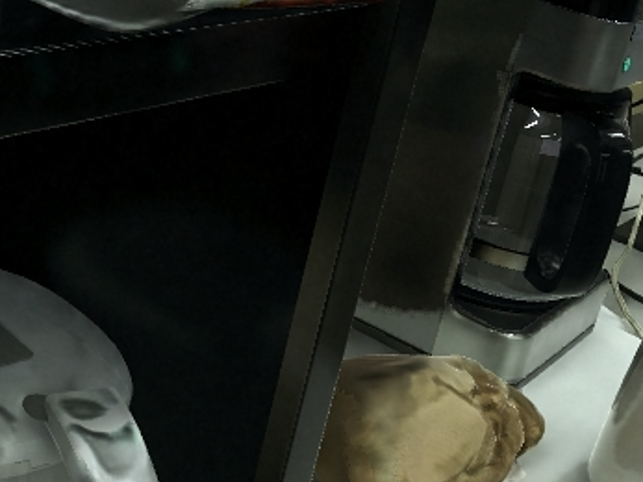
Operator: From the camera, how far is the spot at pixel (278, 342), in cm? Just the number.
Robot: 56.2
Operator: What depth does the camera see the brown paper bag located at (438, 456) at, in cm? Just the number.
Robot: 67.3
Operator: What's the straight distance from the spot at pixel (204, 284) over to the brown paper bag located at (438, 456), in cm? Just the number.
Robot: 18.0
